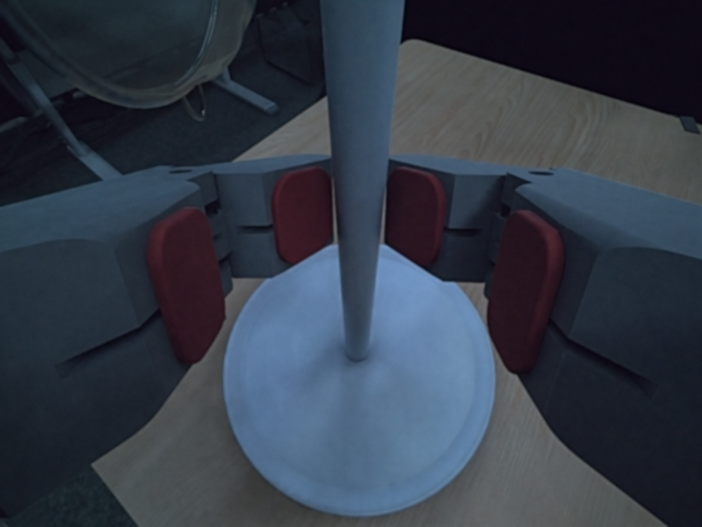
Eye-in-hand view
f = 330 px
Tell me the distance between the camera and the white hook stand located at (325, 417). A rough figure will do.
roughly 9 inches
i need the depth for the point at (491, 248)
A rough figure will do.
roughly 4 inches
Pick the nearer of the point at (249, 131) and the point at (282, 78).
the point at (249, 131)
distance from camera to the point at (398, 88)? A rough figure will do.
roughly 22 inches
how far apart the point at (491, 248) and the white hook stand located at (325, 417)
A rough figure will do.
roughly 7 inches
